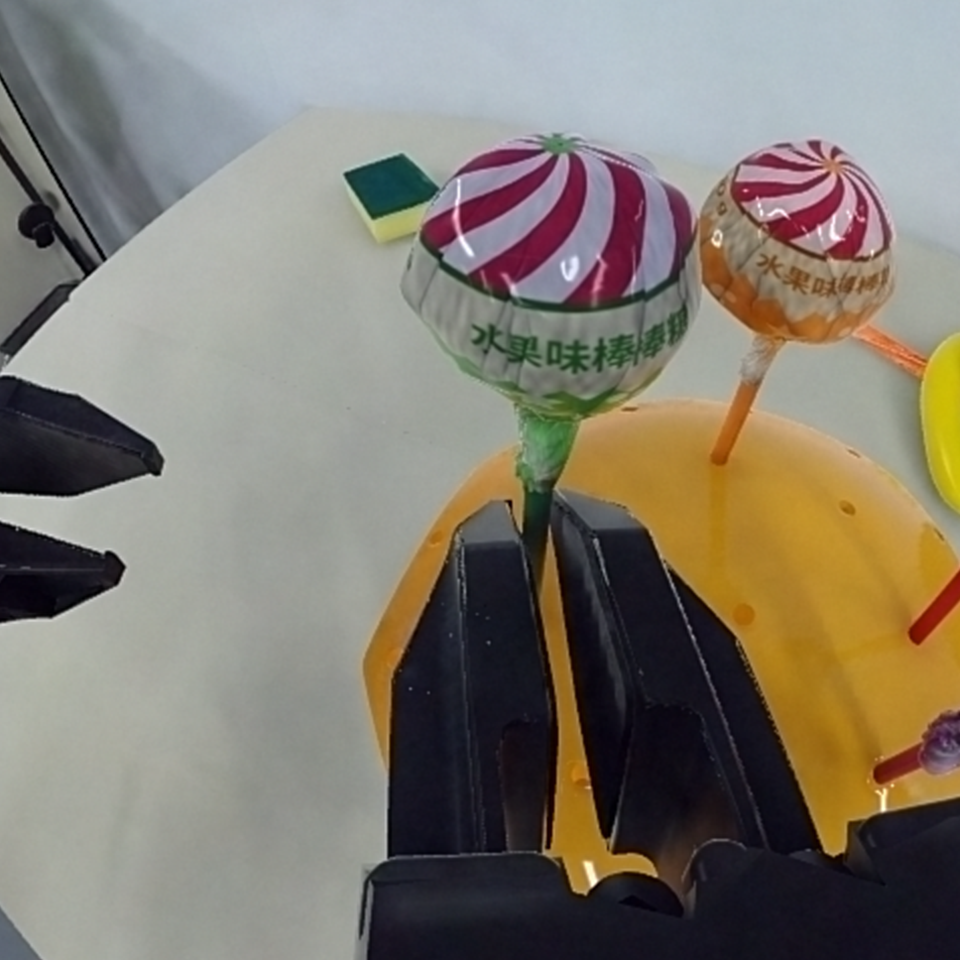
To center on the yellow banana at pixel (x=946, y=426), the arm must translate right.
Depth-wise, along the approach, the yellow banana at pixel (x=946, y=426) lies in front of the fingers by 0.226 meters.
